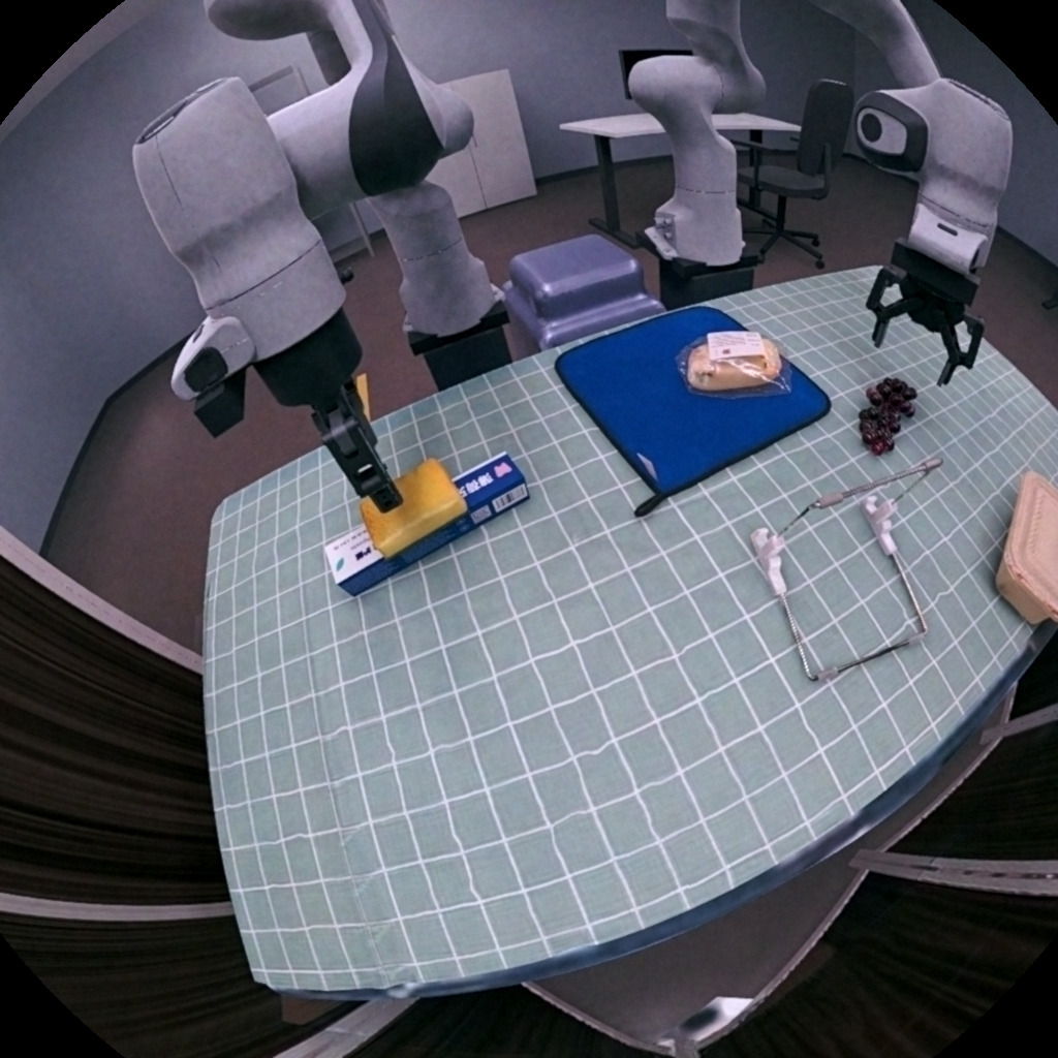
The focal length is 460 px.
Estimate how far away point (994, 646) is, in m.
0.287
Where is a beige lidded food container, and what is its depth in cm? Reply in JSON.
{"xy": [1006, 583], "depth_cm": 29.5}
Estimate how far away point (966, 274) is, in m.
0.221
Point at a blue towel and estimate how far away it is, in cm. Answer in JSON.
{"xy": [646, 414], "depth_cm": 53.0}
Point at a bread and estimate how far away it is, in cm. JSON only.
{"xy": [748, 368], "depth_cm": 48.3}
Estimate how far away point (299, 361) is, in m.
0.252
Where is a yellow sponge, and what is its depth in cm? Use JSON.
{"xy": [413, 525], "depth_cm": 42.2}
